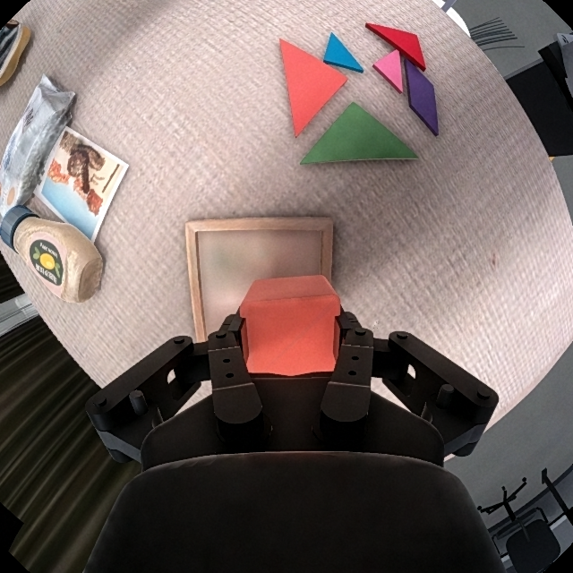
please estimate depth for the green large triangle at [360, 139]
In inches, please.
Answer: Looks like 7.2 inches.
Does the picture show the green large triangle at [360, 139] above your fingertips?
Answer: Yes.
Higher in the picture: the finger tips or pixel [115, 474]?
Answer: In the picture, the finger tips appear higher than pixel [115, 474].
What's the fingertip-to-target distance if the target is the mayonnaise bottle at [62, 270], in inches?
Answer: My estimate: 8.7 inches.
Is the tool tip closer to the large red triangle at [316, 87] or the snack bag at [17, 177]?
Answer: The large red triangle sits closer.
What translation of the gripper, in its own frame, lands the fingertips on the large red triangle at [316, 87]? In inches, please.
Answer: Go 0.8 inches right, 6.8 inches up and 2.7 inches forward.
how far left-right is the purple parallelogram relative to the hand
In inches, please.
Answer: Should be 4.5 inches right.
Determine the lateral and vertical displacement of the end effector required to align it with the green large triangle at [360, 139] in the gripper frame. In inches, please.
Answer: The sideways and vertical offset from the gripper's axis to the green large triangle at [360, 139] is 2.2 inches right and 5.0 inches up.
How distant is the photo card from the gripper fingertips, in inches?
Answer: roughly 10.3 inches
